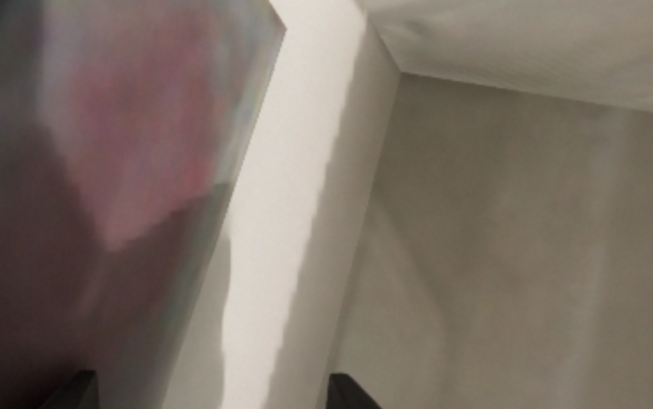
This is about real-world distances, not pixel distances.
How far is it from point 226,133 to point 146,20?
39 mm

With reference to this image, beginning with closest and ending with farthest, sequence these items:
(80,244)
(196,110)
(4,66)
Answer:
(4,66) < (80,244) < (196,110)

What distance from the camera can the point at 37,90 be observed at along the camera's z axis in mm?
74

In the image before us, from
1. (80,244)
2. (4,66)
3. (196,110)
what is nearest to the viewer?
(4,66)

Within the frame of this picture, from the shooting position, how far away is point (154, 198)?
0.106m

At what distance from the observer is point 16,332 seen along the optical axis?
8.2 centimetres

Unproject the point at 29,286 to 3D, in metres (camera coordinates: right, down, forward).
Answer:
(-0.041, 0.011, 0.082)

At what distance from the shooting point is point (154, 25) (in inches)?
3.67

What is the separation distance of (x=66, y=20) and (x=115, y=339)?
0.057 m

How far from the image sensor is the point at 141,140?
0.098 metres

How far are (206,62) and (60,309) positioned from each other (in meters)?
0.050

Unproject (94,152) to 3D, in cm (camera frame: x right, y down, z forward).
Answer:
(-3.4, -0.7, 8.7)

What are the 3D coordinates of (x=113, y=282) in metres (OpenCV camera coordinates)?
(-0.035, 0.013, 0.101)

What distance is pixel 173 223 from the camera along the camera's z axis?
115 mm

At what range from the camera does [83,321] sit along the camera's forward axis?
96 millimetres

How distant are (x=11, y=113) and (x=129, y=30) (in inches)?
0.95

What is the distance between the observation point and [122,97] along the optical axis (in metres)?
0.090

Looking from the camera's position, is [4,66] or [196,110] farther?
[196,110]

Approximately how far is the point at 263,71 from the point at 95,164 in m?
0.060

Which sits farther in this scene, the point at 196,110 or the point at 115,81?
the point at 196,110

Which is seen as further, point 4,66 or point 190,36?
point 190,36

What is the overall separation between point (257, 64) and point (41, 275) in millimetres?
70

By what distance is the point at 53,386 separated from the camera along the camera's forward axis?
94 mm
